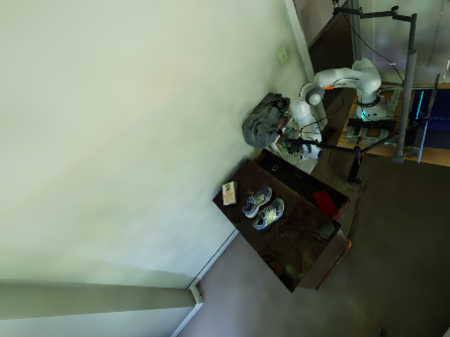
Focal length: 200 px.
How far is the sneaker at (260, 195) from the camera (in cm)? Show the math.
Physical size: about 26.7 cm
Edges: (245, 214), (269, 186)
Apparent size = sqrt((269 - 245)^2 + (214 - 186)^2) = 37 px
Depth = focal length * physical size / apparent size = 200 * 26.7 / 37 = 144.3 cm
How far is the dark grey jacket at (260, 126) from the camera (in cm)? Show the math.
Physical size: about 48.7 cm
Edges: (251, 146), (277, 94)
Apparent size = sqrt((277 - 251)^2 + (146 - 94)^2) = 58 px
Depth = focal length * physical size / apparent size = 200 * 48.7 / 58 = 167.9 cm
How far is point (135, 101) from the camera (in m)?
1.141
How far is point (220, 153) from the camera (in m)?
1.689
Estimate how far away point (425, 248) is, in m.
1.537
